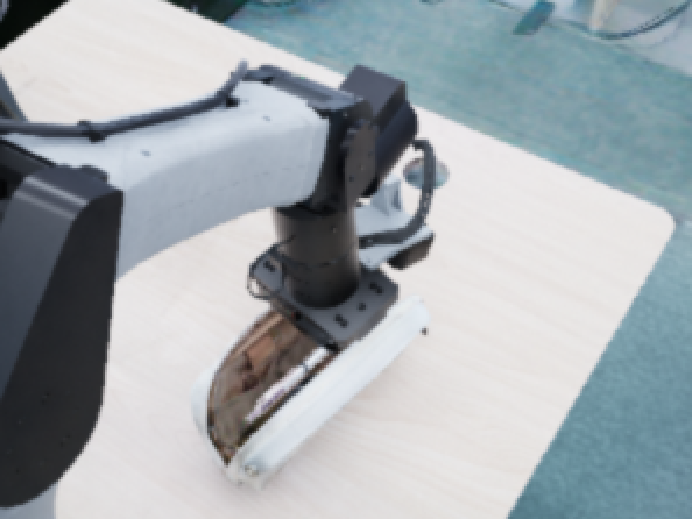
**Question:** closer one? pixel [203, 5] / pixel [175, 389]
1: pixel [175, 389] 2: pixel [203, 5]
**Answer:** 1

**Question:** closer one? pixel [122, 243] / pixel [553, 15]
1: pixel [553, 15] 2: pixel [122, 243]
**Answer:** 2

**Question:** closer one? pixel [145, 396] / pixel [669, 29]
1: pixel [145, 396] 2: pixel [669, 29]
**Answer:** 1

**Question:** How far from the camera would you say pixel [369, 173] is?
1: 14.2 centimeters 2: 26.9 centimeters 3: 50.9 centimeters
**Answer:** 3

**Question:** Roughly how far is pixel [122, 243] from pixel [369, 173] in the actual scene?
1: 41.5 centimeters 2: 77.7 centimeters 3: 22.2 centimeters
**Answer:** 3

